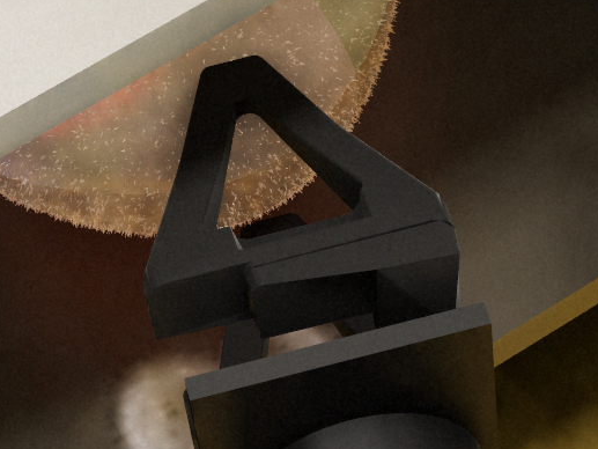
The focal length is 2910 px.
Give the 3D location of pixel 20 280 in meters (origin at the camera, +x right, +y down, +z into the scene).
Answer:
(-0.074, 0.015, 0.772)

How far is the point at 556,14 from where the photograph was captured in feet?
2.64

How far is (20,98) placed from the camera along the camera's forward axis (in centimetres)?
57.3

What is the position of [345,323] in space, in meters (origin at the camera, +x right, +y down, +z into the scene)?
(0.011, 0.024, 0.712)

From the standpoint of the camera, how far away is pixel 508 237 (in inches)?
30.39

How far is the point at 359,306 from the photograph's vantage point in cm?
63.1

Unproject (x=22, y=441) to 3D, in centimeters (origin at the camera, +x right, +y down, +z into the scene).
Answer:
(-7.1, 5.6, 74.9)

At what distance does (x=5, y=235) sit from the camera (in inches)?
30.66

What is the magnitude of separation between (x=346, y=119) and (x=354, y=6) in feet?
0.10

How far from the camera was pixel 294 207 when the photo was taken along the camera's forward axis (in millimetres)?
779

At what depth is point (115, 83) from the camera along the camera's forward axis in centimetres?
58.7

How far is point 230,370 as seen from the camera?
60.7 cm

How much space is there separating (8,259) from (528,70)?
0.15 m

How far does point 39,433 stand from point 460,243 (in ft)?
0.40

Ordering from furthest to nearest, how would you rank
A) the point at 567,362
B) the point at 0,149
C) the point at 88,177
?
the point at 567,362 → the point at 88,177 → the point at 0,149

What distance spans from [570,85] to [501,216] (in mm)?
45

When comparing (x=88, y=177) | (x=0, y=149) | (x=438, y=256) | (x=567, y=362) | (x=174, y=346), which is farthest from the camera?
(x=567, y=362)

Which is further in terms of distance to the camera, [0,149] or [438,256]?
[438,256]

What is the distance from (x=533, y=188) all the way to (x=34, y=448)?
15.0cm

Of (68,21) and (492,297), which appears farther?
(492,297)

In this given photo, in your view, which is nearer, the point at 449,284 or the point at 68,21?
the point at 68,21

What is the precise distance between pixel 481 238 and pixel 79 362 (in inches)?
4.39

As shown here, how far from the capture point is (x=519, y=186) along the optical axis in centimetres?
77.9
